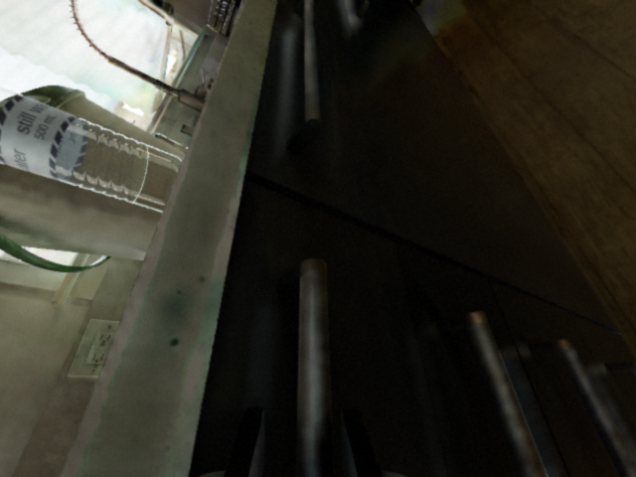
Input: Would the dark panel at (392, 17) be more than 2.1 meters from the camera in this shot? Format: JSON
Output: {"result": false}
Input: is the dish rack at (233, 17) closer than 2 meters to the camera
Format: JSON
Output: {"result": true}
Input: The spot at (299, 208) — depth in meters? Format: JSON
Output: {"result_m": 0.203}
